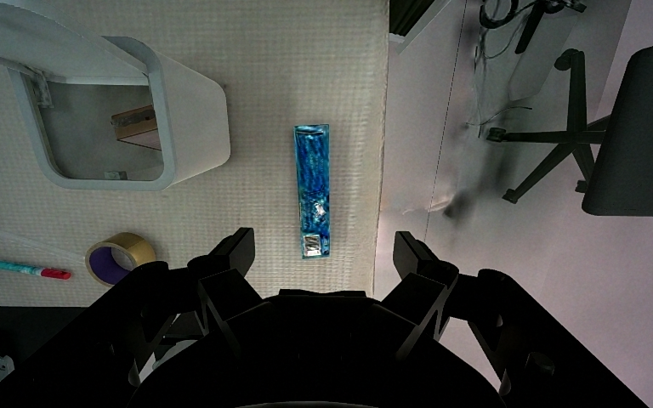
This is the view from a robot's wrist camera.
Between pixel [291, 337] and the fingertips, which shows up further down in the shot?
pixel [291, 337]
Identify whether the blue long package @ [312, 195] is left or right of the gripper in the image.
left
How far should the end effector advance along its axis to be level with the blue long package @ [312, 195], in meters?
0.22
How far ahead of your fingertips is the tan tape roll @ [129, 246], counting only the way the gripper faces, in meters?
0.24
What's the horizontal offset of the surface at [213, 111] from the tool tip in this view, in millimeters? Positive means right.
-155
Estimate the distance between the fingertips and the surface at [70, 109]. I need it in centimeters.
34
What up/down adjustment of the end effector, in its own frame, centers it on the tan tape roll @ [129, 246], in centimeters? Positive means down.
12
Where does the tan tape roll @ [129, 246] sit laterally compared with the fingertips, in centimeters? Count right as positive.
-34
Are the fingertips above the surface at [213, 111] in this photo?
no
